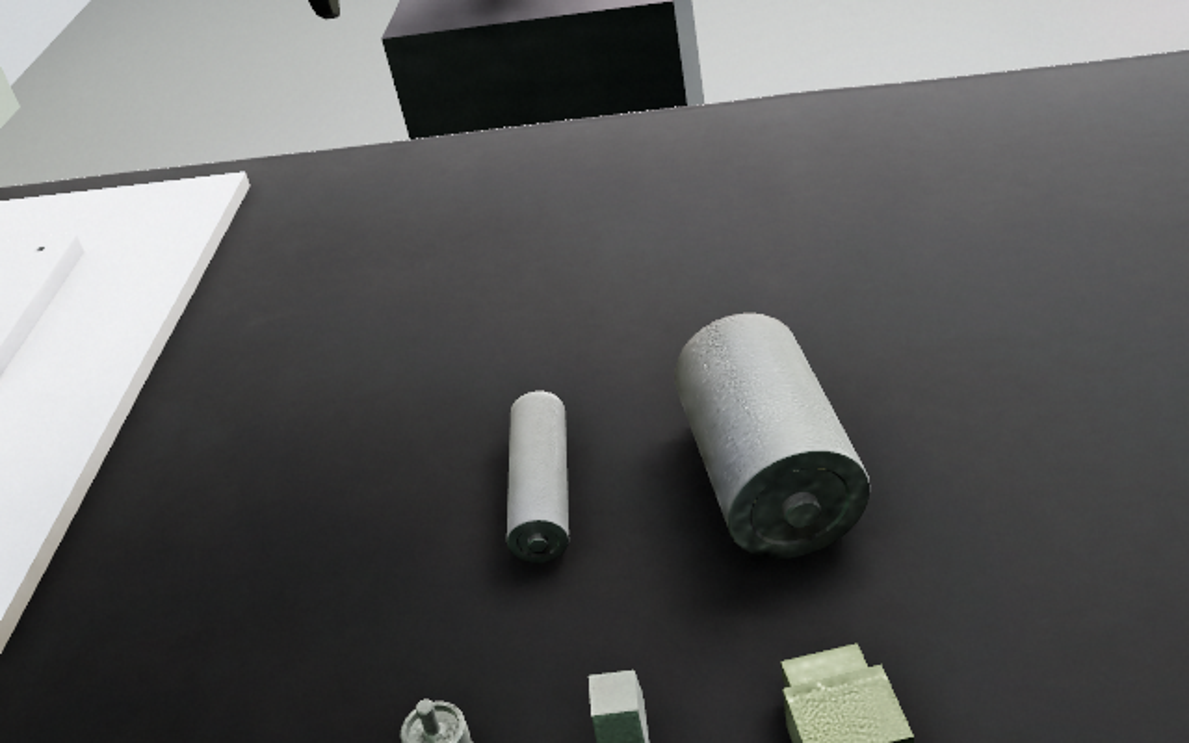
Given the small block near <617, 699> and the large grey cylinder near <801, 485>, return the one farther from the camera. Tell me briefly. The large grey cylinder, it's more distant.
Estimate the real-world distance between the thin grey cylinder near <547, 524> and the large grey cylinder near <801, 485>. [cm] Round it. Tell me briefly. I get 6 cm.
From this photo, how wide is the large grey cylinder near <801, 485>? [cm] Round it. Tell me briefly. My estimate is 3 cm.
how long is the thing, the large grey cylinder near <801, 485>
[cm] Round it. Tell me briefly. It comes to about 6 cm.
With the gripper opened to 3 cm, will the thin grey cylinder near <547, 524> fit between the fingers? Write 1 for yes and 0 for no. 1
